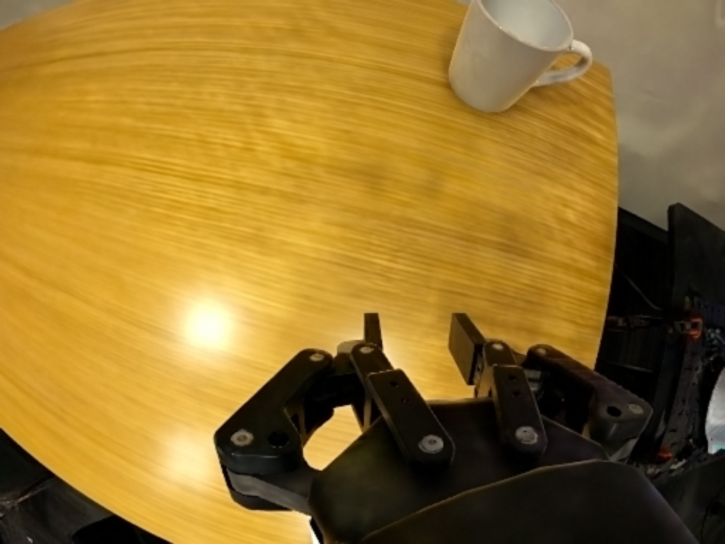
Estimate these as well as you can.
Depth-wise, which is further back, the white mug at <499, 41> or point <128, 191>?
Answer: point <128, 191>
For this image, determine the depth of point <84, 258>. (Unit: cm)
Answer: 29.2 centimeters
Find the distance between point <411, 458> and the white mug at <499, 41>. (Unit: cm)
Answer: 27.5 centimeters
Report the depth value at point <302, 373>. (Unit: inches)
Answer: 4.2 inches
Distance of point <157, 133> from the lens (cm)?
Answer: 30.2 centimeters
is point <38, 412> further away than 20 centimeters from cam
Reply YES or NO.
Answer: YES
